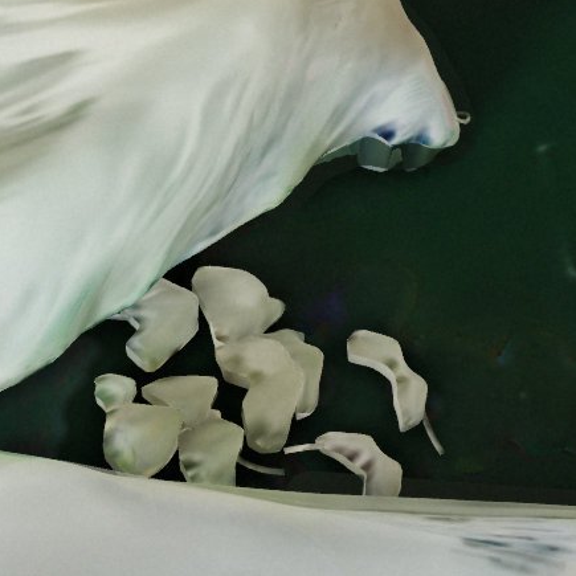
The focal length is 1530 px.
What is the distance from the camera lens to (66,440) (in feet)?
1.58

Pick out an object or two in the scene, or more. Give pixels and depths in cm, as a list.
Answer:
- off-white curved chunk (236, 317): 48.3 cm

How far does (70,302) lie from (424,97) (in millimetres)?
138

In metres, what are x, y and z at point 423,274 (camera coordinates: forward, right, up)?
(0.508, 0.045, 0.004)

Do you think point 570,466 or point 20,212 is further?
point 570,466

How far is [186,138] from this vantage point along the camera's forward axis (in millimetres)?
450

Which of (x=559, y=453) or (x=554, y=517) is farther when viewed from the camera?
(x=559, y=453)

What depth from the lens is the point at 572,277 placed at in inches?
20.07

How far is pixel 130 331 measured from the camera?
19.52 inches

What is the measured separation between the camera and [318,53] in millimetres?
475

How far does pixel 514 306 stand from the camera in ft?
1.66

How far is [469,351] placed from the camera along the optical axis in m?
0.50

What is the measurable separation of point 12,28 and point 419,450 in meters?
0.19

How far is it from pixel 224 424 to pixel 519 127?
0.15m

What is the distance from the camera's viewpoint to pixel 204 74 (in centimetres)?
45.6

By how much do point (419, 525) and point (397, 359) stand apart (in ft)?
0.20

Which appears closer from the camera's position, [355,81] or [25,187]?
[25,187]

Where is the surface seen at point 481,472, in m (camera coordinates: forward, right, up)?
(0.484, 0.061, -0.058)
